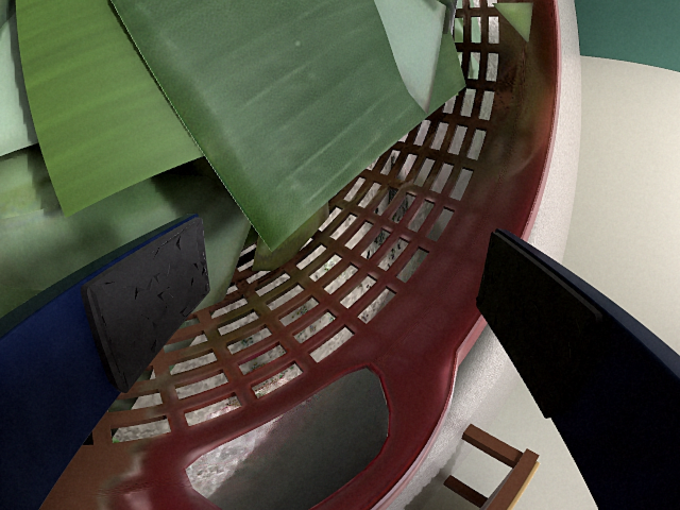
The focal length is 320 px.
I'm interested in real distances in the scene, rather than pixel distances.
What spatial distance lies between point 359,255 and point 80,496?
180mm

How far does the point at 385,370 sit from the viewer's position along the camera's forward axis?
0.436ft

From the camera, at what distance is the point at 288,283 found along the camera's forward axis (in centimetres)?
18.1

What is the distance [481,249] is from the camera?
16.4 centimetres

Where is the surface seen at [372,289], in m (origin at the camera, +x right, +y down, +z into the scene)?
(0.017, 0.019, 0.169)

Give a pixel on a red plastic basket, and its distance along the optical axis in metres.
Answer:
(528, 83), 0.168 metres

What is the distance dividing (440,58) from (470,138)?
58 mm

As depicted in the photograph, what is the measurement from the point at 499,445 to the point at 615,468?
5.563ft

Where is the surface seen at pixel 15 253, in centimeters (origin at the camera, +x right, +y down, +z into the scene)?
(-13.3, -0.1, 8.0)

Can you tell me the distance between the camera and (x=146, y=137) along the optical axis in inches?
3.45

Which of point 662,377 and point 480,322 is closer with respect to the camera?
point 662,377

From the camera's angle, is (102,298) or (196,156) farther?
(196,156)

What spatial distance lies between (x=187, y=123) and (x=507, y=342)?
0.12 metres

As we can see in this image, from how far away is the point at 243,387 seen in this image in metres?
0.12

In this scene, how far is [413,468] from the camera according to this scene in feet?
0.31

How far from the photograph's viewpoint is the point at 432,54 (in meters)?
0.15

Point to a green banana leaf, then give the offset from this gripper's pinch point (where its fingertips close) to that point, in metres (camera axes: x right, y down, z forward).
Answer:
[90,141], offset (-0.082, -0.039, -0.017)

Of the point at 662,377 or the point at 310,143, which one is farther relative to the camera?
the point at 310,143

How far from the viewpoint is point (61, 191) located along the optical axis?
0.239 ft
